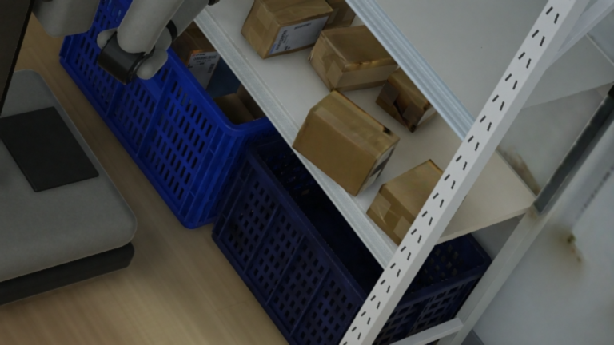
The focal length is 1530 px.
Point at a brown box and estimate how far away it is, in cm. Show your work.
Pixel: (356, 146)
Opposite edges: (307, 114), (382, 171)
Apparent span = sqrt((382 - 307)^2 + (171 - 114)^2) = 94 px
True span ≈ 18.3 cm
Distance = focal length * true span / apparent span = 1530 * 18.3 / 94 = 297.9 cm
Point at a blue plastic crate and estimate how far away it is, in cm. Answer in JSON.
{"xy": [225, 151], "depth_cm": 321.6}
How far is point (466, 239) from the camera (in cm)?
325.2
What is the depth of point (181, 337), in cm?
317.6
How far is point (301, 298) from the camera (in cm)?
320.0
